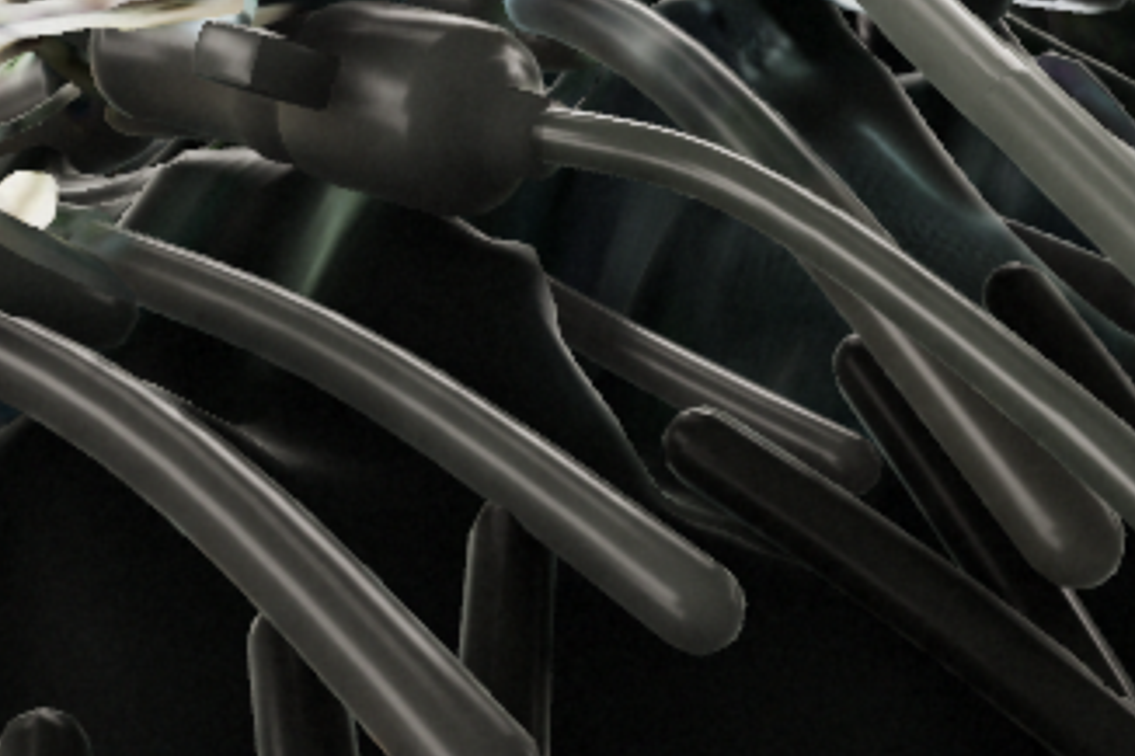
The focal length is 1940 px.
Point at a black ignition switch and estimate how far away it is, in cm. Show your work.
Position in the image: (342, 74)
Endpoints: (306, 173), (349, 0)
Span in the image = √((349 − 306)² + (173 − 0)²) = 178 px
Real span ≈ 1.9 cm
Distance from the camera = focal length × real span ÷ span in the image = 1940 × 1.9 ÷ 178 = 20.7 cm
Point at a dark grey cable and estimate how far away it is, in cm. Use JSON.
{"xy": [715, 604], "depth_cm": 14.7}
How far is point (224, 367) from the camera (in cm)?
20.2
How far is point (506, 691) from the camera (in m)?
0.150
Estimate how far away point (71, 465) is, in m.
0.184
